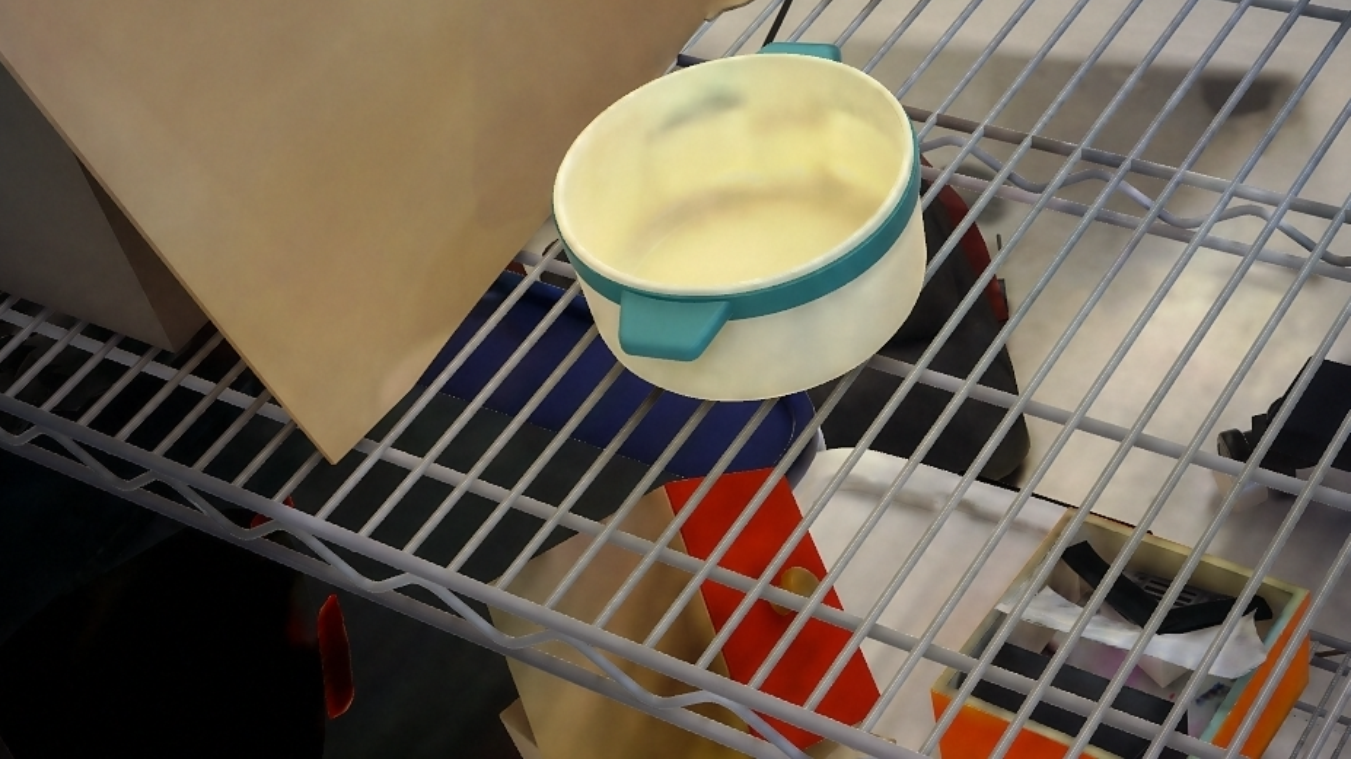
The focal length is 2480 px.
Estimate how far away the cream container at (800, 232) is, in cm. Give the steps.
True size ≈ 11.9 cm
Opposite edges: (580, 284), (920, 170)
Size in the image = sqrt((920 - 580)^2 + (284 - 170)^2) = 359 px
Depth = focal length * true size / size in the image = 2480 * 11.9 / 359 = 82.2 cm
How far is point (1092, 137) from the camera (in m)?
0.906
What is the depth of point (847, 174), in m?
0.901
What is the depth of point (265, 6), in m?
0.870
